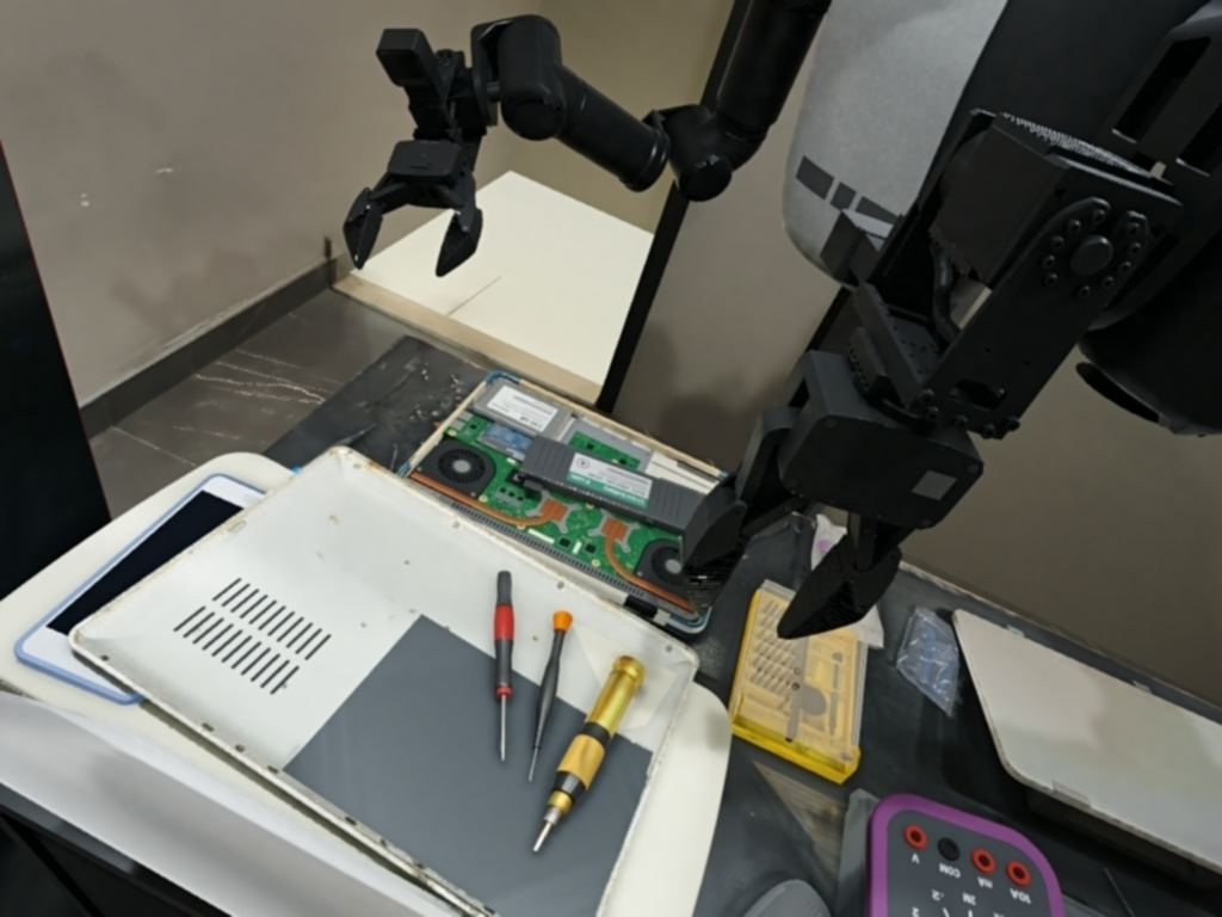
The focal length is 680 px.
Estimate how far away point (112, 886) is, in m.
0.561
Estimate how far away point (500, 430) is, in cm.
74.8
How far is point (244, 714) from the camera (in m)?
0.377
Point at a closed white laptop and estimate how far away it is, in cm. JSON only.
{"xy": [1156, 786], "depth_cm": 61.1}
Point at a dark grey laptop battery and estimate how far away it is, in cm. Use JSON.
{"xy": [587, 475], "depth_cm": 71.8}
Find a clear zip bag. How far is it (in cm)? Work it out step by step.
Position in the image: (937, 679)
Endpoints: (897, 654), (959, 665)
Apparent span = sqrt((959 - 897)^2 + (665 - 654)^2) = 63 px
Physical span ≈ 6.5 cm
Depth = focal length * physical span / apparent span = 680 * 6.5 / 63 = 70.2 cm
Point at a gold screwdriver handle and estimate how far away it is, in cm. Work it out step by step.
Position in the image: (619, 681)
Endpoints: (562, 798), (634, 659)
Apparent span = sqrt((634 - 562)^2 + (798 - 659)^2) = 157 px
Physical span ≈ 10.1 cm
Depth = focal length * physical span / apparent span = 680 * 10.1 / 157 = 43.7 cm
